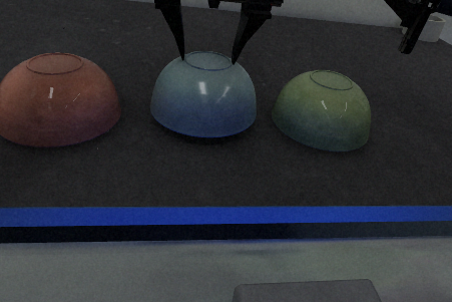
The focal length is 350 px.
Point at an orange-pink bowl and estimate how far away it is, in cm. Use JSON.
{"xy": [58, 117], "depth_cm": 39.2}
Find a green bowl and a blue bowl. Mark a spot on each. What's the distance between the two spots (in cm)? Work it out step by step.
Green bowl: at (321, 118), depth ~ 46.0 cm
Blue bowl: at (198, 80), depth ~ 42.3 cm
Offset in the image plane ~ 16.3 cm
Depth offset = 46.0 - 42.3 = 3.7 cm
Distance = sqrt(offset in the image plane**2 + depth offset**2) = sqrt(16.3**2 + 3.7**2) = 16.7 cm
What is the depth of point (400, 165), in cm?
46.7
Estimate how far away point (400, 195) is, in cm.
41.3
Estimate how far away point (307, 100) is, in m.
0.471
